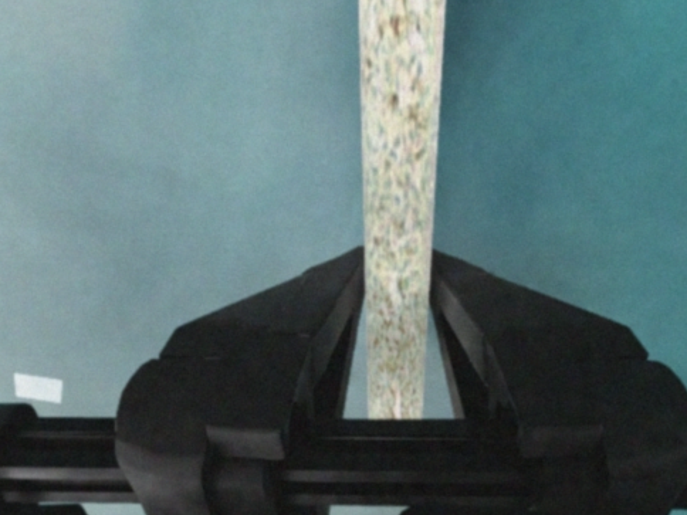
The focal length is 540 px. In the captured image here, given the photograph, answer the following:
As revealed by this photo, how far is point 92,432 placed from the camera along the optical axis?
3.66 inches

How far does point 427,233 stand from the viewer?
12.3cm

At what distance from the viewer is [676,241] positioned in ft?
0.665

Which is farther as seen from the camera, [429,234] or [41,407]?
[41,407]

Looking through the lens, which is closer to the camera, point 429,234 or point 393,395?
point 429,234

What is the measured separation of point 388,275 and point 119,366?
0.182 metres

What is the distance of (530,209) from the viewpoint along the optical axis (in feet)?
0.652

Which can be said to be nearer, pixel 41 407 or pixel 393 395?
pixel 393 395

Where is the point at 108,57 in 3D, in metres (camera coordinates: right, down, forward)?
(-0.075, -0.064, 0.179)

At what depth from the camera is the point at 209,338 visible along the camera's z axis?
0.312 ft

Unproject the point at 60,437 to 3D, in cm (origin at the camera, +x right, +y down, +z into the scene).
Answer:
(-4.8, 3.0, 9.5)

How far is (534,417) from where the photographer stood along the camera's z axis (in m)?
0.077

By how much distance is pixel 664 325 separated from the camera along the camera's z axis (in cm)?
22.7

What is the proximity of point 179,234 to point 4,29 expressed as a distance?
0.085 meters

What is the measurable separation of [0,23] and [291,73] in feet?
0.297

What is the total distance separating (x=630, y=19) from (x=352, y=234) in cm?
11.6

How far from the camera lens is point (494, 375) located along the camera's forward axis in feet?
0.301
